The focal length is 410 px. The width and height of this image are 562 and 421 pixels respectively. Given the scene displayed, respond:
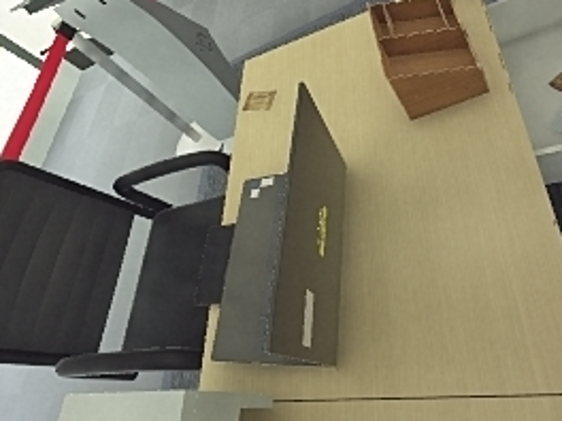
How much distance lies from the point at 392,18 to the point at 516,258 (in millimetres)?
471

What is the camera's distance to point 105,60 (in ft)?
5.44

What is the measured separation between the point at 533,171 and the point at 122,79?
1656 millimetres

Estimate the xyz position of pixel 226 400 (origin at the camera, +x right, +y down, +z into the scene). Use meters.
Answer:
(-0.050, 0.201, 0.501)

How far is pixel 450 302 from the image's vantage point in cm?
55.0

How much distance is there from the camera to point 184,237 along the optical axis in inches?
49.83

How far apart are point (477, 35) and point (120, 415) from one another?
76.7 cm

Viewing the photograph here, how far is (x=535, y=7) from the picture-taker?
2.235 feet

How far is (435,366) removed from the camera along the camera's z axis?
0.54m

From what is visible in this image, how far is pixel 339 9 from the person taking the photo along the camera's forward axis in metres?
1.99

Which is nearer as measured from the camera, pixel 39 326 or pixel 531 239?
pixel 531 239

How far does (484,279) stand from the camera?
534 mm

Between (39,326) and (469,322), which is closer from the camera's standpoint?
(469,322)

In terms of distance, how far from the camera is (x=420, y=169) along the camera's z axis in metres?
0.64

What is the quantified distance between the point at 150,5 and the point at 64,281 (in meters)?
0.90

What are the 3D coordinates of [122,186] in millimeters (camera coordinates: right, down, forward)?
(-428, -90, 1225)

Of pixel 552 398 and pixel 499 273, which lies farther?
pixel 499 273

